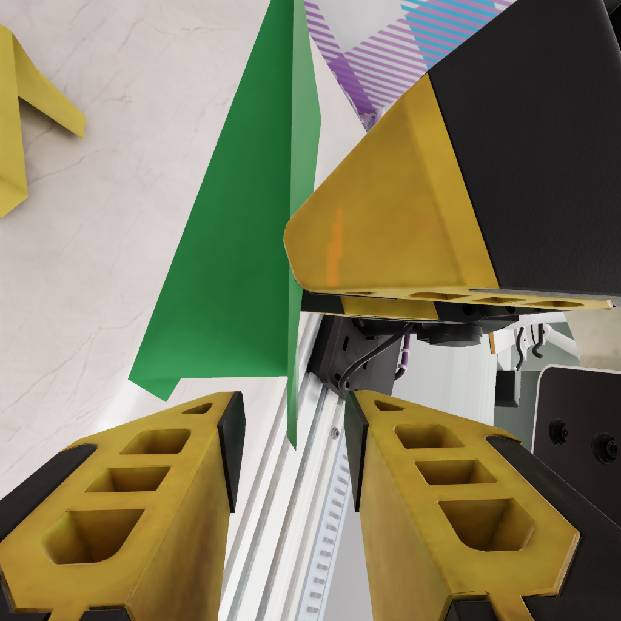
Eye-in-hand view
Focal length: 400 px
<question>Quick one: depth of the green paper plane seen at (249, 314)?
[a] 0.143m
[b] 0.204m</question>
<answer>a</answer>
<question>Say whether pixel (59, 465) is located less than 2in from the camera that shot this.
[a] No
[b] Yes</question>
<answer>a</answer>
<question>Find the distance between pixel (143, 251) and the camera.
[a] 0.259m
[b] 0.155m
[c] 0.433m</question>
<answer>a</answer>
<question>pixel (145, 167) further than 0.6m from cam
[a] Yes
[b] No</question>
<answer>b</answer>
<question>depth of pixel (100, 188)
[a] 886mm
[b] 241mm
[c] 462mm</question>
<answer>b</answer>
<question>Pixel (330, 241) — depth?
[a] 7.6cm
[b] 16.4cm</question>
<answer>a</answer>
